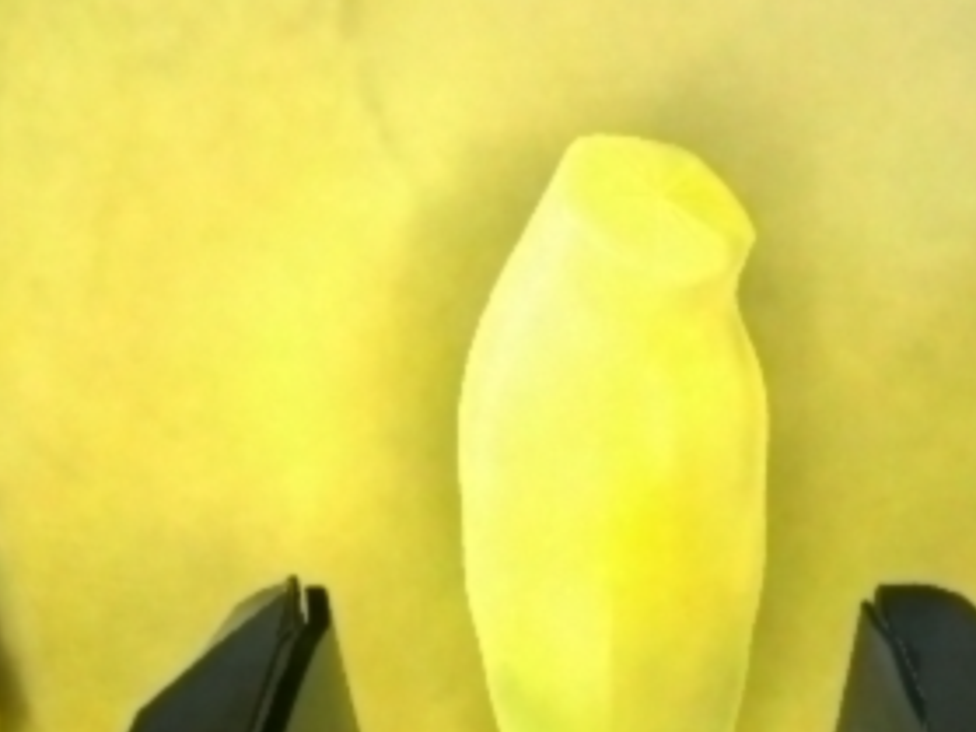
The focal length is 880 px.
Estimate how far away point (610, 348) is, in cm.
7.0
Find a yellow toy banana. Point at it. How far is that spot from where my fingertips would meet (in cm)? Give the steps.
Where the fingertips would meet: pixel (605, 665), depth ≈ 9.2 cm
Yellow toy banana: pixel (610, 344), depth ≈ 7.0 cm
Ahead = object depth - fingertip depth = 7.0 - 9.2 = -2.2 cm
Right of the fingertips ≈ 0.0 cm
Down from the fingertips ≈ -3.3 cm
Straight-line distance = √(ahead² + right² + down²) = √((-2.2)² + 0.0² + (-3.3)²) = 4.0 cm
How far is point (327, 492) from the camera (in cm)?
11.1
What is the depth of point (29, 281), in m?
0.099
